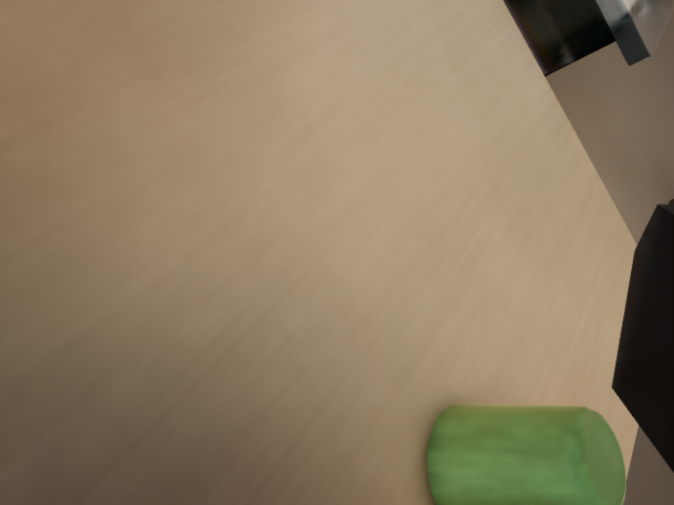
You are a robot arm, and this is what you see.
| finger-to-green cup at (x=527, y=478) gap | 0.295 m |
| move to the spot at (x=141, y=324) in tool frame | left by 0.068 m; down by 0.098 m; forward by 0.166 m |
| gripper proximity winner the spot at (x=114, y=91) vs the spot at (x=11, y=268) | the spot at (x=11, y=268) |
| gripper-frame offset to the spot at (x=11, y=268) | left by 0.108 m; down by 0.065 m; forward by 0.149 m |
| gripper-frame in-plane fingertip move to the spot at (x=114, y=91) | left by 0.087 m; down by 0.013 m |
